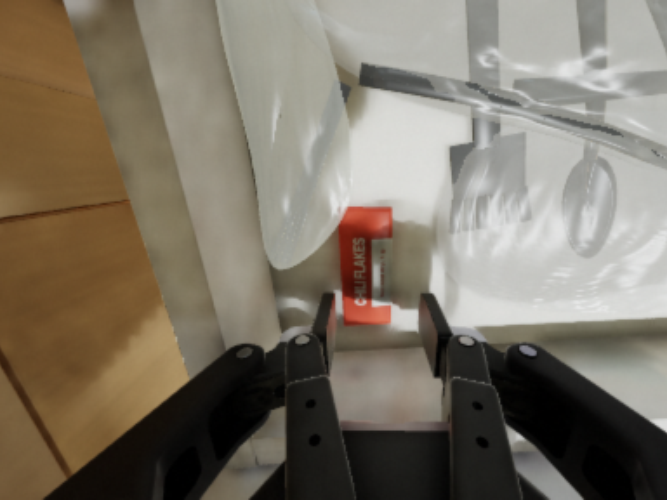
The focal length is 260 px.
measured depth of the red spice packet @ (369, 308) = 14.5cm.
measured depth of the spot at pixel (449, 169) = 12.0cm.
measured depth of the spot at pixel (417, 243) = 13.4cm.
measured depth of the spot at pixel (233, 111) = 11.8cm.
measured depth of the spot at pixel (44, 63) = 15.4cm.
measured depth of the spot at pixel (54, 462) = 18.2cm.
